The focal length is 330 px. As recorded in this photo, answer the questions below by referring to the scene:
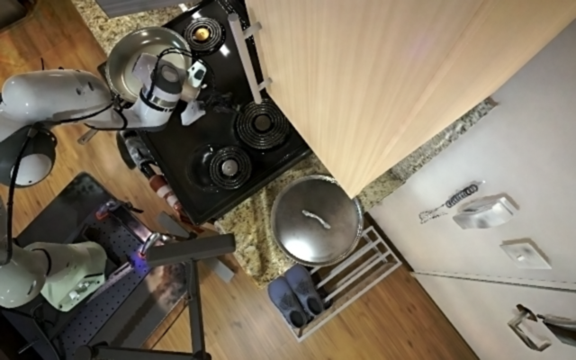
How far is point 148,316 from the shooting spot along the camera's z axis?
3.533 ft

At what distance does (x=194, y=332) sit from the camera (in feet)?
2.316

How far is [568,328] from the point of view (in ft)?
2.557

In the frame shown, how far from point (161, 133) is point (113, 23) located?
1.958ft

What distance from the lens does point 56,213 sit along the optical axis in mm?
1180

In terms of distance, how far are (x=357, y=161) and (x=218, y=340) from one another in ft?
5.913

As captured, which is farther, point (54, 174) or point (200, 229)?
point (54, 174)

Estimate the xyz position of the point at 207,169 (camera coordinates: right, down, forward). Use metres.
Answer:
(-0.287, -0.037, 1.172)

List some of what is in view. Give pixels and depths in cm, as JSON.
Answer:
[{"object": "shoe", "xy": [302, 280], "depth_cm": 154.6}, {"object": "burner", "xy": [230, 168], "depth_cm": 112.4}, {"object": "drip pan", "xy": [202, 157], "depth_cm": 117.6}, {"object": "silver lid", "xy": [310, 235], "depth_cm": 110.2}, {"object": "cabinet door", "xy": [357, 57], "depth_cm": 25.1}]

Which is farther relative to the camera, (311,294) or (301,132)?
(311,294)

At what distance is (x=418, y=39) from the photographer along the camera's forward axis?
0.183m

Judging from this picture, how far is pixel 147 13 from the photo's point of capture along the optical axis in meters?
1.389

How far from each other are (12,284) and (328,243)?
825 mm

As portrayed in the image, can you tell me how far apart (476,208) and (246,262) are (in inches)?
27.84

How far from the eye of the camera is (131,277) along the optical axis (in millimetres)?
1099

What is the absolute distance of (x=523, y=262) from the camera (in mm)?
790

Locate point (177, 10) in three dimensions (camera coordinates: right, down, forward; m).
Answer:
(-0.464, -0.714, 1.383)

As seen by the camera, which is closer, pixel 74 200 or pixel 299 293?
pixel 74 200
